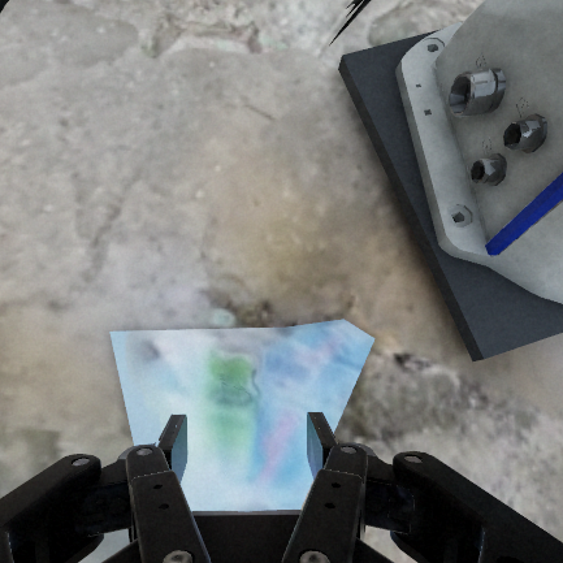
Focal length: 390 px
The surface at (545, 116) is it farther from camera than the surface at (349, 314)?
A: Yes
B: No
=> B
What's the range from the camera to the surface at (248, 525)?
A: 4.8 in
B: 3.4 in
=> B
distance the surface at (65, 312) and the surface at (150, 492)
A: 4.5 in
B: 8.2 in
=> B
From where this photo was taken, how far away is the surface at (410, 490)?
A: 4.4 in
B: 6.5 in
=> A
